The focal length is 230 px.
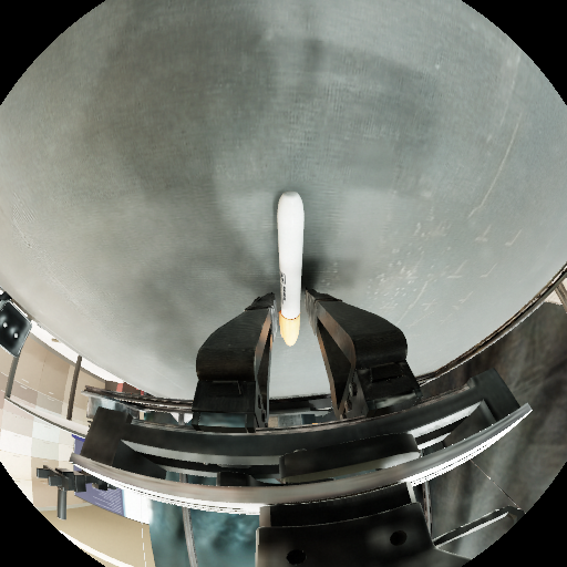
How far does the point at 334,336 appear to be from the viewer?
91 millimetres

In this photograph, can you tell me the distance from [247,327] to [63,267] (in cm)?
13.8

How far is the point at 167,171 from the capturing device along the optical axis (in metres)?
0.076

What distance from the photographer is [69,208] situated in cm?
7.6

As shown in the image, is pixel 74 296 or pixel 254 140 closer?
pixel 254 140

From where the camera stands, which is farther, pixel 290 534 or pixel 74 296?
pixel 74 296

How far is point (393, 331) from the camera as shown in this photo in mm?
72

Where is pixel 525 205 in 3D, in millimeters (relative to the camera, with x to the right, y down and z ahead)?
(173, -56, 92)

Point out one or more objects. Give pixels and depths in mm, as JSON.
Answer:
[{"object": "white pen", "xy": [292, 233], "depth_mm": 94}]

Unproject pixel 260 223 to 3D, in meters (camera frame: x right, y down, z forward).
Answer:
(-0.010, -0.028, 0.103)

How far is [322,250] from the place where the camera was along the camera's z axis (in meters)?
0.120

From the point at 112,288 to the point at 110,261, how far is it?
0.095ft

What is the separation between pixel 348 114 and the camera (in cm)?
6.5

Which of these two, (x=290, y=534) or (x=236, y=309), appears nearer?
(x=290, y=534)

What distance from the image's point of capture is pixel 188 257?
0.377ft

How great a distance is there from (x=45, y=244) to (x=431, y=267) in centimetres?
25.9

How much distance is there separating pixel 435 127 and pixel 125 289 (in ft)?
0.637

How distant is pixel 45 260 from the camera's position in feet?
0.318
